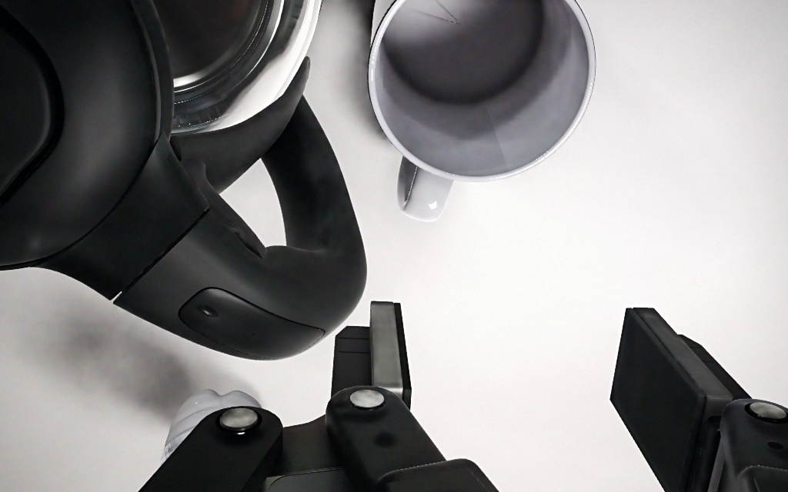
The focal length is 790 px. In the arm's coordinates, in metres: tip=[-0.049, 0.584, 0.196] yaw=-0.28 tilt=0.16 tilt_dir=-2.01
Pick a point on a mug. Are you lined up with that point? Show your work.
Mug: pixel (510, 113)
Where the gripper would land: (439, 53)
Gap right in the picture ≈ 0.033 m
Gap up in the picture ≈ -0.018 m
Picture right, in the arm's axes = (cos(yaw), sin(yaw)) = (cos(-0.28), sin(-0.28)) = (0.961, -0.276)
Picture up, in the arm's axes = (-sin(yaw), cos(yaw)) = (0.276, 0.961)
Move = gap right × picture right + gap up × picture up = 0.033 × (0.961, -0.276) + (-0.018) × (0.276, 0.961) = (0.027, -0.026) m
New position = tip + move = (-0.049, 0.584) + (0.027, -0.026) = (-0.022, 0.558) m
Length of the move = √(0.027² + (-0.026)²) = 0.037 m
Lined up (within 0.02 m)? 0.037 ≥ 0.02, so no
